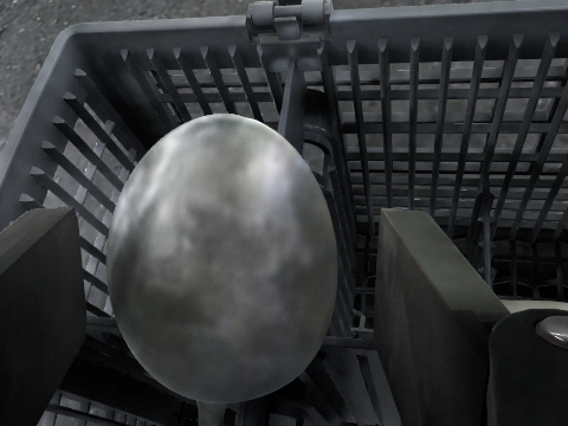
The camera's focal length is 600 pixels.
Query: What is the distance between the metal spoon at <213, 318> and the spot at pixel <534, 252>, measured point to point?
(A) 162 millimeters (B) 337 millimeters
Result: A
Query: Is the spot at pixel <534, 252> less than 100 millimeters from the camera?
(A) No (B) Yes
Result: A
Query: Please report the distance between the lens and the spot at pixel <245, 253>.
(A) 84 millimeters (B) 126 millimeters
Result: A
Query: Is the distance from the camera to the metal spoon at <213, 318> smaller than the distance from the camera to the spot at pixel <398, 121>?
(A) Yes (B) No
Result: A
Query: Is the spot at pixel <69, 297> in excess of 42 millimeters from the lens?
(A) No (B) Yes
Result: B
